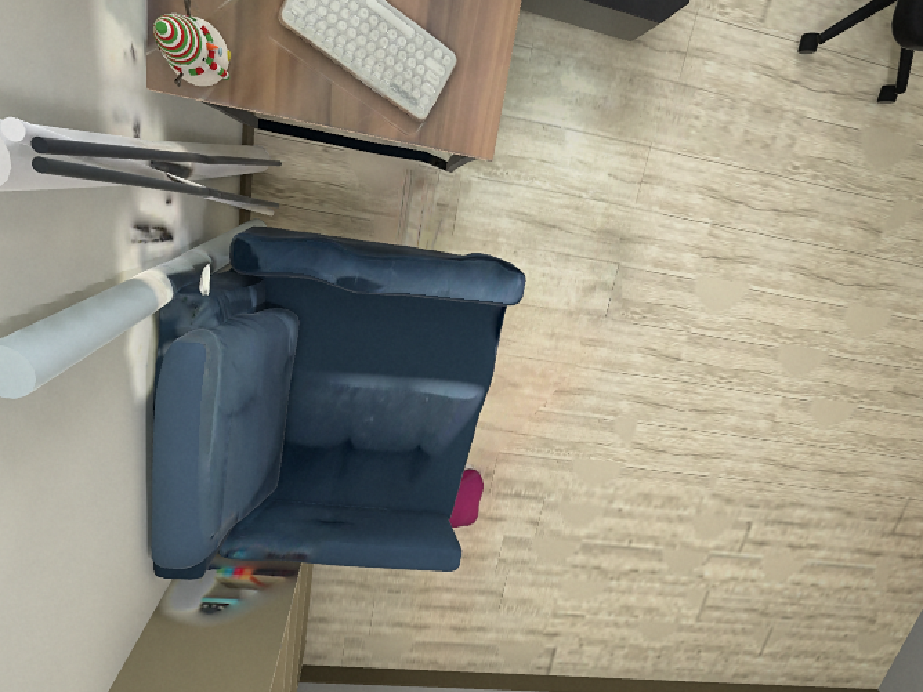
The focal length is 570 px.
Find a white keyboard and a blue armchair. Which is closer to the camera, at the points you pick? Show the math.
White keyboard: pixel (384, 50), depth ~ 101.0 cm
Blue armchair: pixel (354, 416), depth ~ 162.1 cm
Depths: 101.0 < 162.1
Answer: white keyboard
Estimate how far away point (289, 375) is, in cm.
150.6
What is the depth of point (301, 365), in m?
1.534
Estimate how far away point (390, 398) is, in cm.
160.8
